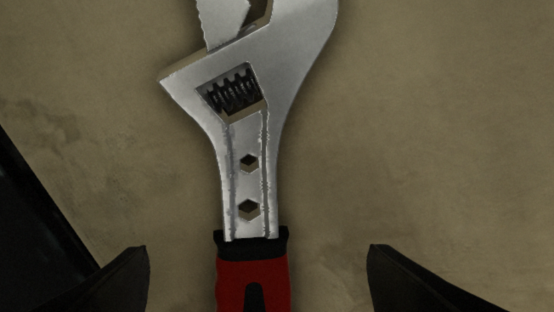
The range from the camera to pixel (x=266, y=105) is 7 in.
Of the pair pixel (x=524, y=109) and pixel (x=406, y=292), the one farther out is pixel (x=524, y=109).
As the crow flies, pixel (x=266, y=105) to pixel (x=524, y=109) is 4 in.
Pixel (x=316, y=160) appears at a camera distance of 8 in.
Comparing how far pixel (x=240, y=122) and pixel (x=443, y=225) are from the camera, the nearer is pixel (x=240, y=122).
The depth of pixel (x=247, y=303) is 8 in.
